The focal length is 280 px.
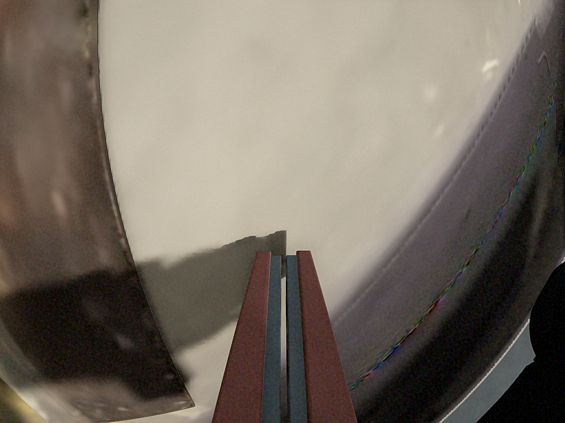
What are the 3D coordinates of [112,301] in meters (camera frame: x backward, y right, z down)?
(-0.077, -0.055, 0.029)

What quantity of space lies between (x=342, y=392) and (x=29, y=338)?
0.107m

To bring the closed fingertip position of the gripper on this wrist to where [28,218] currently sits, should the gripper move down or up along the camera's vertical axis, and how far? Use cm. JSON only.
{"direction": "up", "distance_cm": 2.0}

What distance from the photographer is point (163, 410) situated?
0.360 feet

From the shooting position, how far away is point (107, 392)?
9.1 cm

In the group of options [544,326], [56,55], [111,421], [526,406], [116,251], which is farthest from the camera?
[544,326]

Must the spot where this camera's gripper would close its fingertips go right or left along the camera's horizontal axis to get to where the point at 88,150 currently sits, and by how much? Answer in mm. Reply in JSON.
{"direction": "left", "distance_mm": 49}

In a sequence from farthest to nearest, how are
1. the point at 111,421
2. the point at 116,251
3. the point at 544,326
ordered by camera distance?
the point at 544,326, the point at 111,421, the point at 116,251

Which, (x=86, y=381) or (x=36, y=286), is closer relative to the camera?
(x=36, y=286)

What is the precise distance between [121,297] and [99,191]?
0.118 feet

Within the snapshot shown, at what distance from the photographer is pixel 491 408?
0.957 m

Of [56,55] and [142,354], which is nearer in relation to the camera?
[56,55]

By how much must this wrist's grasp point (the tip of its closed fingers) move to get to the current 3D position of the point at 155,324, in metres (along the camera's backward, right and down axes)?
(-0.003, -0.045, 0.018)

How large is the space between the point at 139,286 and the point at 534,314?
1716 millimetres

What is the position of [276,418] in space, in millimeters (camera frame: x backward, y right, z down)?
(-38, -1, 34)

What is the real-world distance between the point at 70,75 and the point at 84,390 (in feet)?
0.403

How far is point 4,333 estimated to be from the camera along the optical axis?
0.060 meters

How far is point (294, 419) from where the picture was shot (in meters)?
0.037

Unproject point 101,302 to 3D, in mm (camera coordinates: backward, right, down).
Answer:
(-75, -59, 30)

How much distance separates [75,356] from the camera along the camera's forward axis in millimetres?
78

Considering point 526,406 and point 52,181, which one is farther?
point 526,406

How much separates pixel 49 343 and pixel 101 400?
4.4 centimetres

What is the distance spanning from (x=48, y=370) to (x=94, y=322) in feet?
0.136

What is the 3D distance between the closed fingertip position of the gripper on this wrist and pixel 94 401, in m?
0.110

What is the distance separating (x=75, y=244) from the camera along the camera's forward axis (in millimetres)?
65

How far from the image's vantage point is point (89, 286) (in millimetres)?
71

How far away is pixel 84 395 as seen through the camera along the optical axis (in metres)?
0.086
